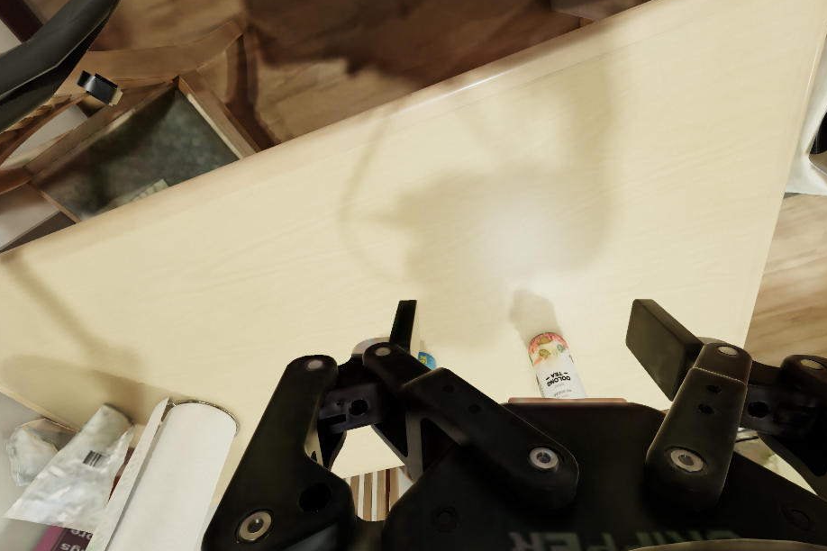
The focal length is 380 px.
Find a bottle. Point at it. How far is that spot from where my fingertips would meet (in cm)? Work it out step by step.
Where the fingertips would meet: pixel (518, 308), depth ≈ 16.9 cm
Bottle: pixel (552, 375), depth ≈ 58.5 cm
Forward = object depth - fingertip depth = 58.5 - 16.9 = 41.6 cm
Right of the fingertips ≈ 13.8 cm
Down from the fingertips ≈ 12.2 cm
Distance = √(forward² + right² + down²) = √(41.6² + 13.8² + 12.2²) = 45.5 cm
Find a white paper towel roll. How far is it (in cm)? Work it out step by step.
Pixel: (162, 512)
Opposite edges: (114, 489), (199, 530)
Apparent size = √((199 - 114)² + (530 - 489)²) = 94 px
Physical size ≈ 14.6 cm
Depth = focal length · physical size / apparent size = 380 · 14.6 / 94 = 59.0 cm
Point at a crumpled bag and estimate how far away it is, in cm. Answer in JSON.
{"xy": [91, 475], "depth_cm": 69.1}
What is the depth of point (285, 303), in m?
0.587
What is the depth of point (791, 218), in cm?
143.1
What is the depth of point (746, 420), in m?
0.109
